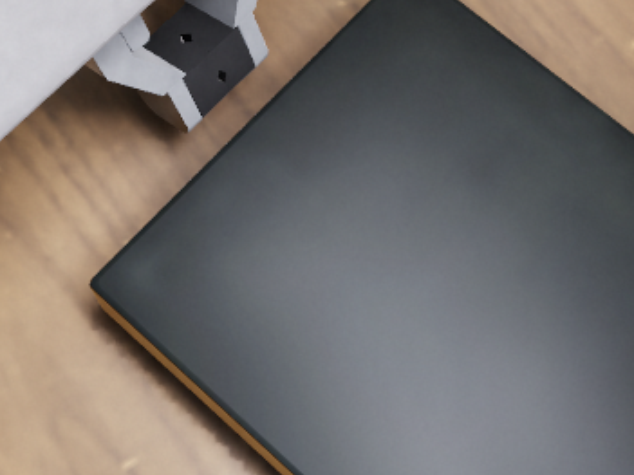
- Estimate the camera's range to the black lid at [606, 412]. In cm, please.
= 23.4
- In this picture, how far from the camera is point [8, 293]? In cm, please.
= 25.7
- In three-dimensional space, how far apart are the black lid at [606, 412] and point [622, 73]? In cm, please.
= 9.7
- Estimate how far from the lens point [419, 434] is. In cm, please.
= 23.1
